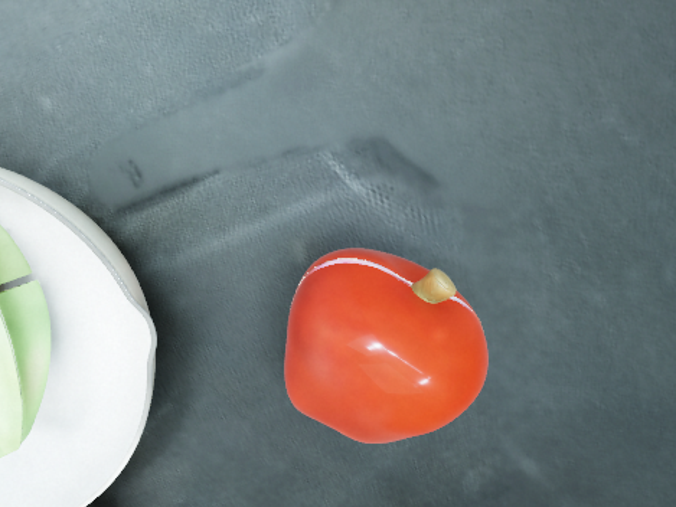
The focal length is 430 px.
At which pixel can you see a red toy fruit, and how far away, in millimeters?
(352, 316), 114 millimeters

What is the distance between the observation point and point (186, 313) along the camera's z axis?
148mm

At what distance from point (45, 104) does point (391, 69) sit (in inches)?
4.32

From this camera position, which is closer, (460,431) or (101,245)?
(101,245)

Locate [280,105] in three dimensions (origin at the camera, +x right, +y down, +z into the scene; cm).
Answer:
(-2.1, -4.8, 13.5)

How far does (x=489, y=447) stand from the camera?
199 mm

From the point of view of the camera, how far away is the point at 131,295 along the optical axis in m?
0.105

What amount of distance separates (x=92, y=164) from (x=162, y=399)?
90 mm

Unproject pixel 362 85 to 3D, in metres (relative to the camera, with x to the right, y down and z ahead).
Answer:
(0.005, -0.054, 0.140)

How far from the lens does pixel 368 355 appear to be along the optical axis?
0.112 metres

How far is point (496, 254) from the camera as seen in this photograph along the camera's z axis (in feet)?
0.565

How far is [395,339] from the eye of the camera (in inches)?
4.43

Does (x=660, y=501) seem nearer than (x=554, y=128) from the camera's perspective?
No

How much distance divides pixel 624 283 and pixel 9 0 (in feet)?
0.744

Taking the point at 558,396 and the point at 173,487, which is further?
the point at 558,396

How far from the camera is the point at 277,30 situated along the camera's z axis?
0.127 m

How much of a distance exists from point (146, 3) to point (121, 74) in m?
0.022

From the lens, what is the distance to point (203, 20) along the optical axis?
0.120m
